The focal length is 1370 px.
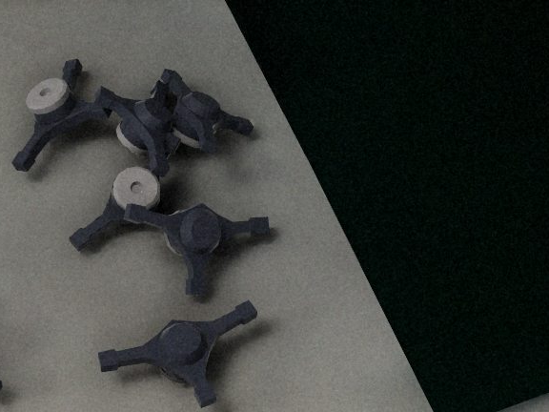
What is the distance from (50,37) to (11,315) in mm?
86

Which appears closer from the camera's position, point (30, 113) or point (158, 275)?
point (158, 275)

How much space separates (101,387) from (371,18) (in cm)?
13.6

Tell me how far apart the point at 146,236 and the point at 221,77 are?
0.179ft

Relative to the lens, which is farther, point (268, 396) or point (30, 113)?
point (30, 113)

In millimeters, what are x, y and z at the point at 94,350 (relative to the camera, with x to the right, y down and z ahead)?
(-42, 33, 318)

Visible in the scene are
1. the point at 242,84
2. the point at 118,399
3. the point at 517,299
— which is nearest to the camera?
the point at 118,399

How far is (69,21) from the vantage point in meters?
0.374

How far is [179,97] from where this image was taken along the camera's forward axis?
348mm

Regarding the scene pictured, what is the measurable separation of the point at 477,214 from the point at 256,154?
0.192ft

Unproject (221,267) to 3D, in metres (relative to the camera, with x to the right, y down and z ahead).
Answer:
(-0.013, 0.015, 0.333)

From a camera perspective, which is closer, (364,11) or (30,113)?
(30,113)

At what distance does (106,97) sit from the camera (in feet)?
1.102

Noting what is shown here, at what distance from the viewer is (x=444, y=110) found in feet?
1.210

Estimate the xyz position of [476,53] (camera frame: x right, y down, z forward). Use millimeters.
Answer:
(56, -42, 381)

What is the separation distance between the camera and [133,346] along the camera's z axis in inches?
12.57

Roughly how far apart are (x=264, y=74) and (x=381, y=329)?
8.3cm

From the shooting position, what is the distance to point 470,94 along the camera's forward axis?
0.373m

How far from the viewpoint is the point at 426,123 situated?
366mm

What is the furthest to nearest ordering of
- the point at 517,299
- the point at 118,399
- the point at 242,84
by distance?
1. the point at 242,84
2. the point at 517,299
3. the point at 118,399

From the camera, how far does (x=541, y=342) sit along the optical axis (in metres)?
0.330

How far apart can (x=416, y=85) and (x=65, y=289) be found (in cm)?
11.3

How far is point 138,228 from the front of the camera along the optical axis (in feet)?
1.108
